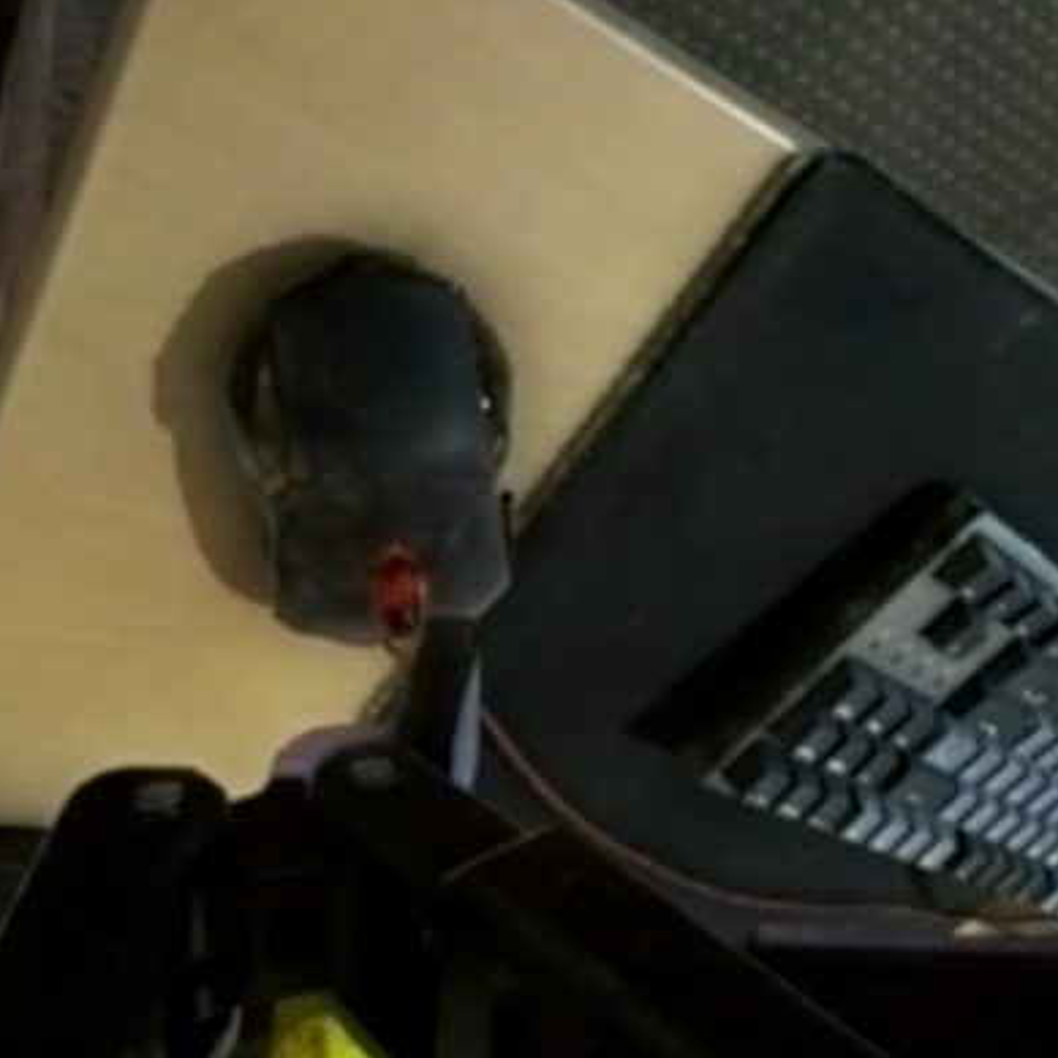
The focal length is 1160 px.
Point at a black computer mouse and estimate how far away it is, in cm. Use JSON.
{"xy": [409, 482], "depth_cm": 26.6}
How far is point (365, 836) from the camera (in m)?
0.102
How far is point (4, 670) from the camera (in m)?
0.323
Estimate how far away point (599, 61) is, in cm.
25.1
